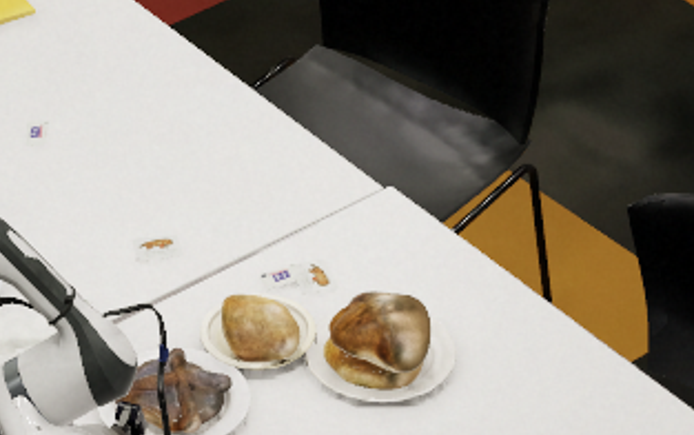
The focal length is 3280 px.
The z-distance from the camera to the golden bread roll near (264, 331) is 13.3 ft.
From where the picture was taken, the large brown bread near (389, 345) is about 13.2 ft away.
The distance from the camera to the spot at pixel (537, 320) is 13.7 ft.
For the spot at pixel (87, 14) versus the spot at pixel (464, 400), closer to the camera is the spot at pixel (464, 400).
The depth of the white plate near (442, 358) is 13.5 ft.
